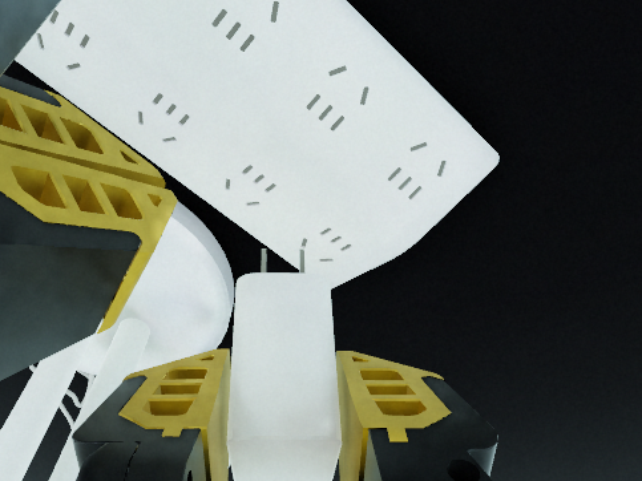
Between pixel (475, 265) and the white plug adapter at pixel (267, 344), the lens is nearest to the white plug adapter at pixel (267, 344).
Between pixel (35, 177) and pixel (278, 146), the greater distance from the camera belongs to pixel (278, 146).
From the camera's viewpoint, the farther of pixel (262, 350) and pixel (210, 36) is pixel (210, 36).
In this image, the depth of pixel (281, 112) is roughly 20.6 centimetres.
Pixel (471, 300) lies at roughly 31.2 centimetres from the camera.
